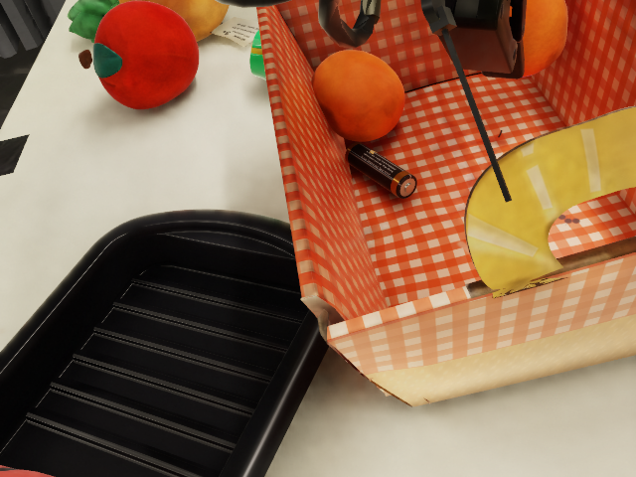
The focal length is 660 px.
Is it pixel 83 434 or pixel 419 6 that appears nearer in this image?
pixel 83 434

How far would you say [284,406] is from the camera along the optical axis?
263mm

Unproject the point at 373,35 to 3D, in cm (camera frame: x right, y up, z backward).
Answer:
(3.4, 12.5, -40.5)

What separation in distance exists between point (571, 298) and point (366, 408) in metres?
0.11

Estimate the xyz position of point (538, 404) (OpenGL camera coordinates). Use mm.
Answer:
(91, -69, -273)

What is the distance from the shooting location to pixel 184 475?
11.03 inches

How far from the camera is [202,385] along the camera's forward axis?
313 millimetres

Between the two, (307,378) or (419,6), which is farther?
(419,6)

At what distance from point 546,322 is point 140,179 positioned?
307 millimetres

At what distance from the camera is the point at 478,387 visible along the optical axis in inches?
10.83

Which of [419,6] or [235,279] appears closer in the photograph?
[235,279]

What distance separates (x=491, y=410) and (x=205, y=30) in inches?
16.38

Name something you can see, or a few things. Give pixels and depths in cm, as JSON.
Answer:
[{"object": "orange fruit", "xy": [346, 83], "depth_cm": 36.9}, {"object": "small battery", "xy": [385, 168], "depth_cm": 36.3}, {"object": "red toy fruit", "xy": [149, 77], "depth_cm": 48.0}]

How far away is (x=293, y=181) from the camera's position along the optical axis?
24.8cm

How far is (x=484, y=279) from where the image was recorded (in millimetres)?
195

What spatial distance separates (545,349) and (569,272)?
5.6 centimetres

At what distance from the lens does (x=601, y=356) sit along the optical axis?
0.890ft

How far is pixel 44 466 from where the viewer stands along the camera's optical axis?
29.8 centimetres
